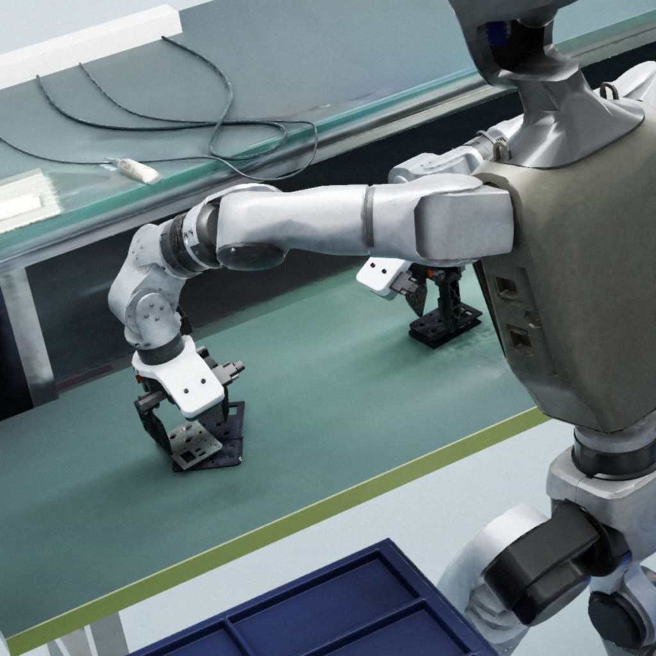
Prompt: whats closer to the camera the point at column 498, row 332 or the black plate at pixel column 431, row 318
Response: point at column 498, row 332

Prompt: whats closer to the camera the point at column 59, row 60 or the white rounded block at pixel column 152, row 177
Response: white rounded block at pixel column 152, row 177

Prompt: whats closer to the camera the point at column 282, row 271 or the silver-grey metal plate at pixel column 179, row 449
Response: silver-grey metal plate at pixel column 179, row 449

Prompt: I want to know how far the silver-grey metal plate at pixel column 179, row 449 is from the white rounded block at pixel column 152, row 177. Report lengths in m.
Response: 0.31

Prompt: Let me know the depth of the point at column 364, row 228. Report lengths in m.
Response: 1.44

